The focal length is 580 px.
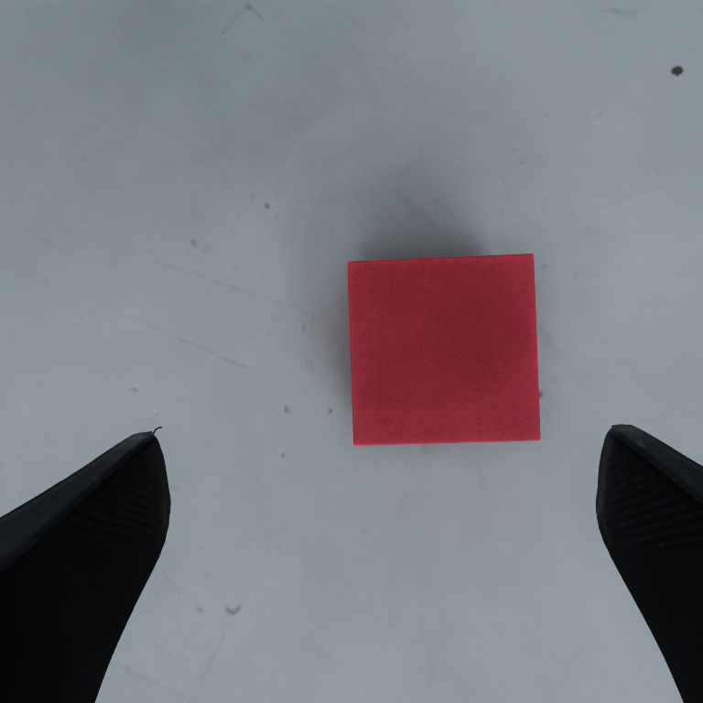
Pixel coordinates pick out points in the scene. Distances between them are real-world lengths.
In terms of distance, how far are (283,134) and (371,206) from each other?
41 millimetres

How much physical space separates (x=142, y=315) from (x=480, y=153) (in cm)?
13.5

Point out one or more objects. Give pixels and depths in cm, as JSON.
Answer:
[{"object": "red cube", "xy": [475, 372], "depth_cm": 15.4}]

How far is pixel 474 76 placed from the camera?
0.205 meters

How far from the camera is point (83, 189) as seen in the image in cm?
21.1

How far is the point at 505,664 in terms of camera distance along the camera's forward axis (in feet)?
0.665

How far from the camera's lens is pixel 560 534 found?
20.2 centimetres

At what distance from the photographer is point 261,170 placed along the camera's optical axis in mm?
208

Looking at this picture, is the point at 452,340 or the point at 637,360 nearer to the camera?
the point at 452,340

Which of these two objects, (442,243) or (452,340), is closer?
(452,340)

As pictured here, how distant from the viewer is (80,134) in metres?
0.211

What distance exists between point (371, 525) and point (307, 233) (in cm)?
10.7

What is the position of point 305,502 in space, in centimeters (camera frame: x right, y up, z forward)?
(-1.7, -5.4, 20.6)

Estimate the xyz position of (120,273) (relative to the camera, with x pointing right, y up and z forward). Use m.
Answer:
(-0.084, 0.029, 0.210)

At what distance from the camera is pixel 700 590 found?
0.084 meters

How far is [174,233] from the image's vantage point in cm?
20.9

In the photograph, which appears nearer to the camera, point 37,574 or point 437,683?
point 37,574

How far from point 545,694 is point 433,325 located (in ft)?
0.470
